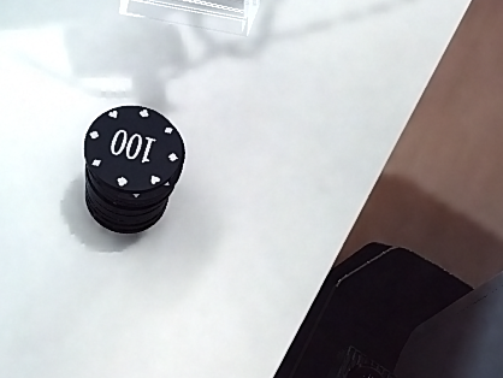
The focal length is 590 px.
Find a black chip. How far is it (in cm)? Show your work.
Position in the image: (142, 155)
Opposite edges: (84, 149), (181, 149)
Size in pixels = 181 - 84 = 97 px
Physical size ~ 3.8 cm
Depth = focal length * physical size / size in pixels = 590 * 3.8 / 97 = 23.1 cm
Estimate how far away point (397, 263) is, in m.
0.95
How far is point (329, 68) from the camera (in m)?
0.34
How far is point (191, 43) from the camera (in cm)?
33.3
